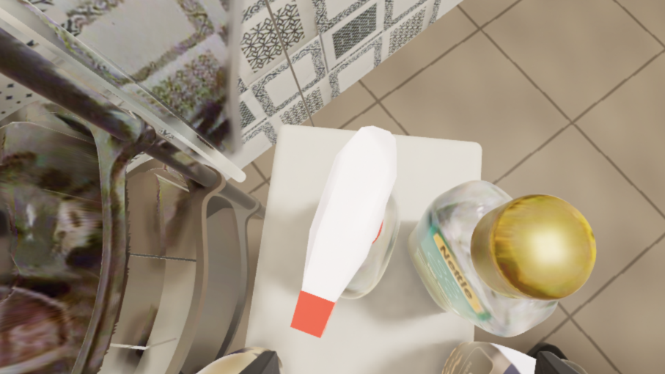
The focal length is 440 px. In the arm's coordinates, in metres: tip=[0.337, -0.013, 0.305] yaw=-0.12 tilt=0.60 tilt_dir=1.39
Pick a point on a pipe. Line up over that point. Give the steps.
Pipe: at (18, 13)
Spot straight below the gripper: (380, 304)
Error right in the image ~ -0.282 m
Error up in the image ~ 0.224 m
Image right, in the arm's axes = (cos(yaw), sin(yaw)) = (cos(-0.12), sin(-0.12)) = (0.993, -0.120)
Image up, in the arm's axes = (-sin(yaw), cos(yaw)) = (0.120, 0.993)
Move = error right * image right + error up * image up = -0.282 * (0.993, -0.120) + 0.224 * (0.120, 0.993) = (-0.253, 0.256) m
Target = tip + move = (0.337, -0.013) + (-0.253, 0.256) = (0.084, 0.243) m
Length of the move = sqrt((-0.253)**2 + 0.256**2) = 0.360 m
Lined up to begin with (within 0.02 m)? 0.360 >= 0.02, so no
